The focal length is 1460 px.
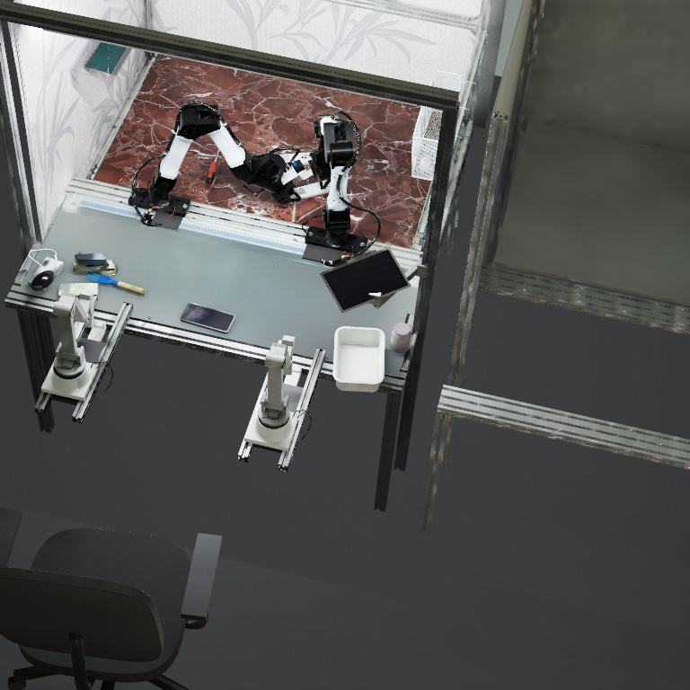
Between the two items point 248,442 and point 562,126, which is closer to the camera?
point 248,442

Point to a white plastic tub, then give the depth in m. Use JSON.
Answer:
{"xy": [353, 346], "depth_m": 4.503}

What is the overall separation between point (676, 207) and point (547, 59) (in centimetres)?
67.4

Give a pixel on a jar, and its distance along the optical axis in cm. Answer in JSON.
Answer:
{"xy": [402, 345], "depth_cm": 446.3}

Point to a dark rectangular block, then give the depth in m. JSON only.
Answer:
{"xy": [96, 260], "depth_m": 4.592}

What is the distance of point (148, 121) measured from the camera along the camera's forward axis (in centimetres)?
510.2

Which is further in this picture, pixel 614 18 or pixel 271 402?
pixel 614 18

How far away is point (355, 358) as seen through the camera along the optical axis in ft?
14.681

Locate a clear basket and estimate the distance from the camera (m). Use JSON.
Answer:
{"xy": [88, 81], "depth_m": 4.672}

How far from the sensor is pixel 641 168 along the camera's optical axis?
507.3 cm

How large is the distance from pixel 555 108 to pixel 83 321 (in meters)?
1.910

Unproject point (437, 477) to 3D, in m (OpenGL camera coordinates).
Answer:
(0.298, -0.428, -4.708)

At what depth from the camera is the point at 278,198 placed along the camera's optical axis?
480.9 cm

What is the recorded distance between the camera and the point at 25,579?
3555 millimetres

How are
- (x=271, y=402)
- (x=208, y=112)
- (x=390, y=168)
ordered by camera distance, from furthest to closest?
(x=390, y=168) > (x=208, y=112) > (x=271, y=402)

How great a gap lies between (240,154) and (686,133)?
159.6 cm

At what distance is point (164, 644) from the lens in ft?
13.631

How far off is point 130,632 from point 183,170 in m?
1.776

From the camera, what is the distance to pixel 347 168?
14.815ft

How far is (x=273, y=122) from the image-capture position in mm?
5129

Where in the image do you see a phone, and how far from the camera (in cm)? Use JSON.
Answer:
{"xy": [208, 314], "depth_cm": 454.7}

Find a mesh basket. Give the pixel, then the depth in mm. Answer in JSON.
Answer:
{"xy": [422, 128], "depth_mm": 4786}

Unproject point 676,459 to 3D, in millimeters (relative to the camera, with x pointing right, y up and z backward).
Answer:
(981, -338, -4303)
